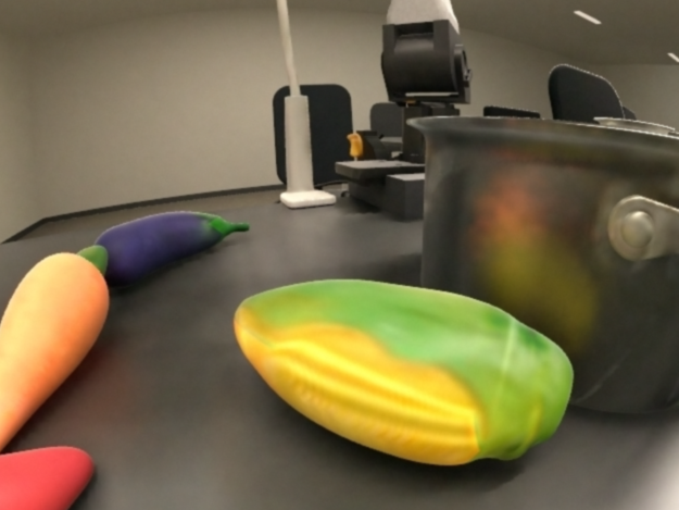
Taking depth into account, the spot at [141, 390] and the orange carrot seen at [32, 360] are 1.6 inches apart.
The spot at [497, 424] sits 2.4 inches from the camera.
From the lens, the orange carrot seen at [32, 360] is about 3.3 inches away.
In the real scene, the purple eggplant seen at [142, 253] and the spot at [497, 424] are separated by 7.6 inches, point to point.
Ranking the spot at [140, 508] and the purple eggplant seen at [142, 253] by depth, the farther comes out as the purple eggplant seen at [142, 253].
